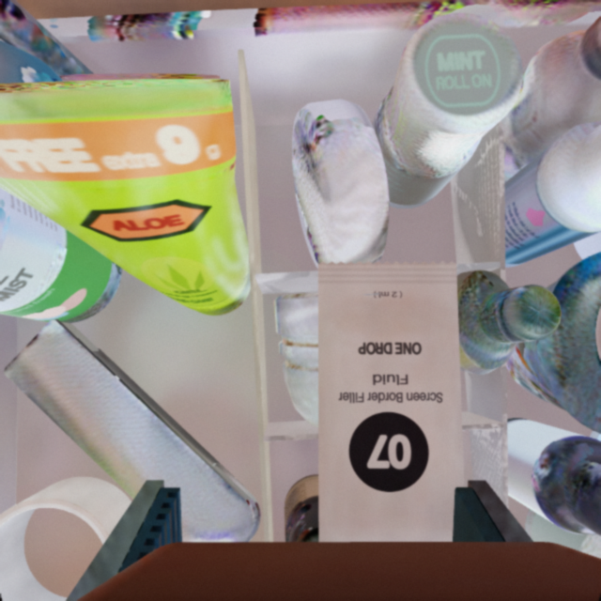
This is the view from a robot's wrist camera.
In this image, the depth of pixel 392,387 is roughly 6.2 inches.
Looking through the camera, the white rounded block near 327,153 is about 6.6 inches away.
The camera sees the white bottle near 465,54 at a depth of 5.8 inches.
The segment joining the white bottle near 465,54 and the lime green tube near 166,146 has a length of 3.9 inches.
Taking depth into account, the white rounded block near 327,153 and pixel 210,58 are 1.8 inches apart.
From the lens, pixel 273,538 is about 8.3 inches away.
